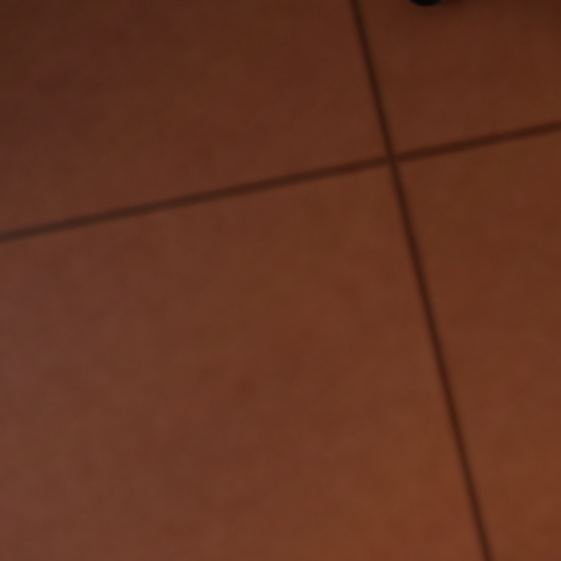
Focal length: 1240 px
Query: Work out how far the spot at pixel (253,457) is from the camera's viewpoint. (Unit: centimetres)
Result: 57.4
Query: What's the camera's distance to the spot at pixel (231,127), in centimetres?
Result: 59.7
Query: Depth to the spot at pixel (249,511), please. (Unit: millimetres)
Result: 570
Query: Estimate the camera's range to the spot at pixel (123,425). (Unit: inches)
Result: 22.6
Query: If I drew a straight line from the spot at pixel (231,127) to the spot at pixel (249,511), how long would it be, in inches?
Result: 7.2
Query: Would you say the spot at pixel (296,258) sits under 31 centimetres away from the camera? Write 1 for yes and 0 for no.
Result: 0
